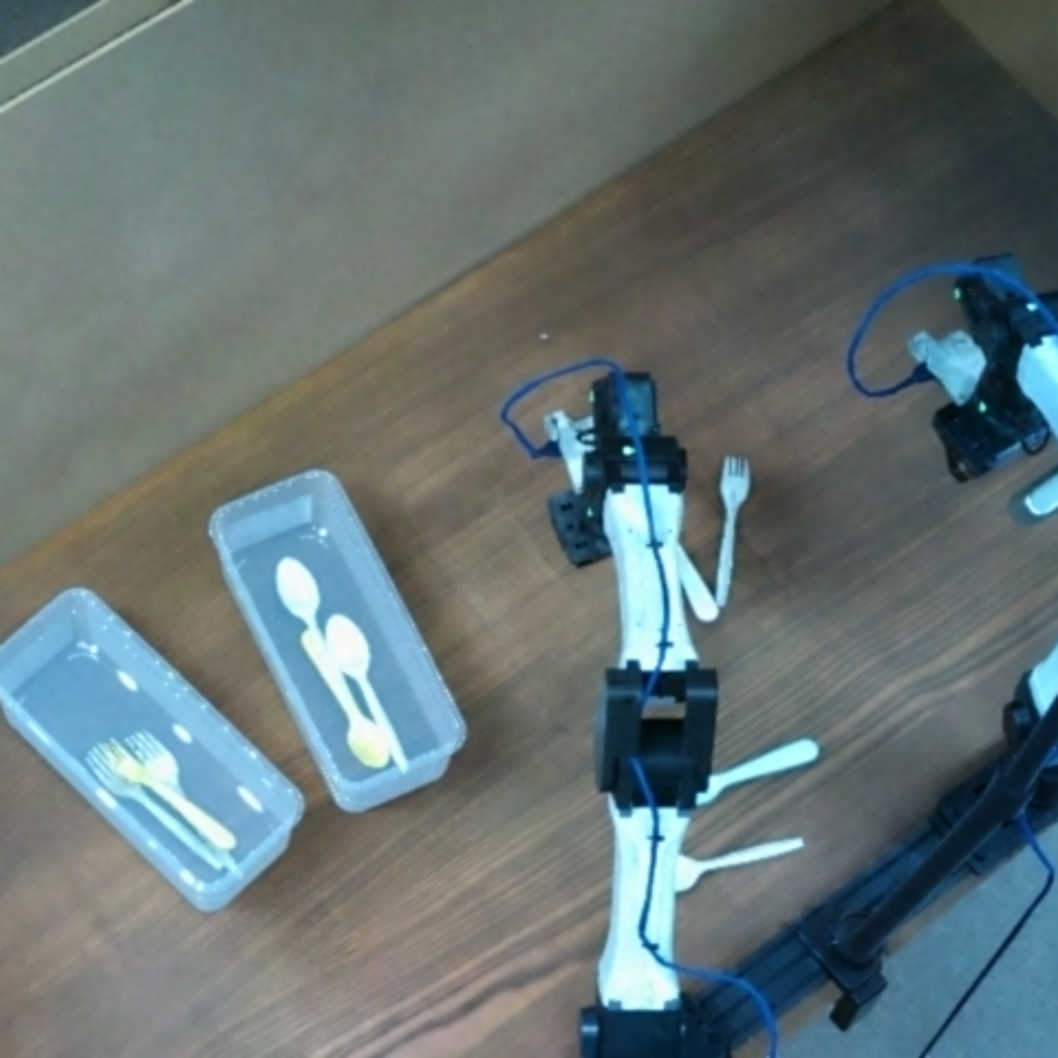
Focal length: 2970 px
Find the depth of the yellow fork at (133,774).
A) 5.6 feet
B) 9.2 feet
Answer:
B
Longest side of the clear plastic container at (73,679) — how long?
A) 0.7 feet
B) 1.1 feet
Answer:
B
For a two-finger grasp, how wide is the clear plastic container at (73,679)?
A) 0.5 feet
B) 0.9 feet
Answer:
A
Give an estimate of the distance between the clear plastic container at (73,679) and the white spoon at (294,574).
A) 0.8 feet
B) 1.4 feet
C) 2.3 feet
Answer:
A
